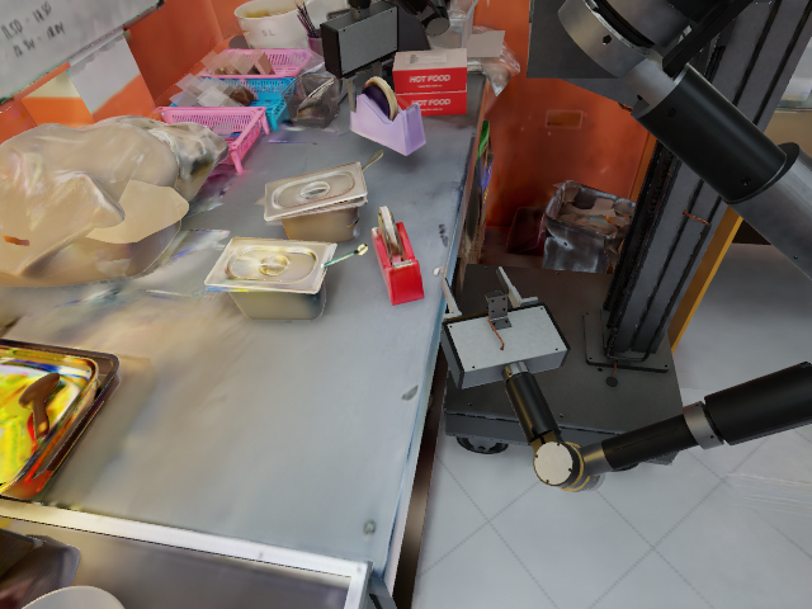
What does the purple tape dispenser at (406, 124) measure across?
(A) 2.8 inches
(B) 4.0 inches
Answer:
B
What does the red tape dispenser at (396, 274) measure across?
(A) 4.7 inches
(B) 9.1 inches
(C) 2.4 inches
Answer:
C
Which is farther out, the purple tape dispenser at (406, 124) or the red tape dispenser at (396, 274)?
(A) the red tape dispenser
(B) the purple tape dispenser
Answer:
B
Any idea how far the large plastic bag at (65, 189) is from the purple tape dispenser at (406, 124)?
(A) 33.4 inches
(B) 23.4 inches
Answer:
B
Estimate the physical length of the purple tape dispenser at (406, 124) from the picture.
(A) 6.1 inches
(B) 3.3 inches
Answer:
A
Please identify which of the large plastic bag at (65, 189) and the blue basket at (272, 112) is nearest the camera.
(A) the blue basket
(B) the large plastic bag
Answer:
B
